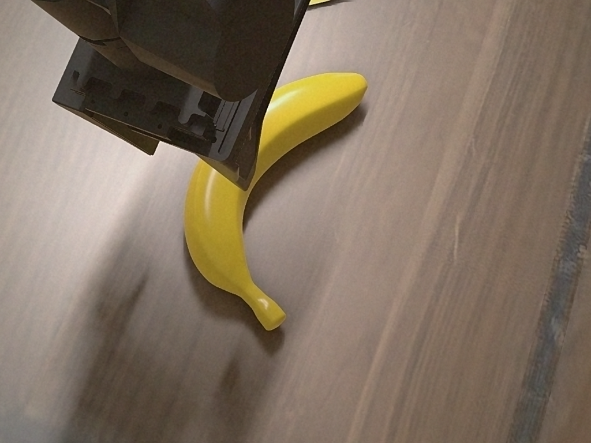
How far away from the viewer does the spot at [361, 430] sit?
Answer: 823 mm.
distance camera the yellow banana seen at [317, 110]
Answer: 870 mm.
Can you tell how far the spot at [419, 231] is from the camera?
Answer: 877 mm.
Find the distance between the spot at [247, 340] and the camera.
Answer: 840 mm.
